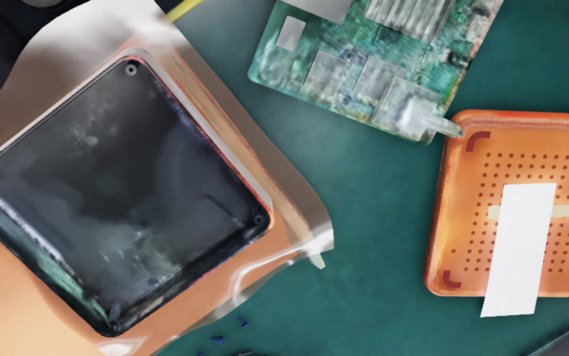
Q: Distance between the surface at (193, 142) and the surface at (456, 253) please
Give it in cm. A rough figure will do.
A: 18 centimeters.
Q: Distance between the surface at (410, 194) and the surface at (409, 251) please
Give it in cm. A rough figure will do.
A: 4 centimeters.
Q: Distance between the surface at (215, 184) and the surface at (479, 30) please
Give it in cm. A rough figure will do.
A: 18 centimeters.
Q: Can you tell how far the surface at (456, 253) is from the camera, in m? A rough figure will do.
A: 0.44 meters.
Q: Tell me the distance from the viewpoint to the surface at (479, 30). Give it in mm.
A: 391 millimeters.
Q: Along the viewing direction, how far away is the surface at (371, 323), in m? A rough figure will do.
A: 0.47 meters.
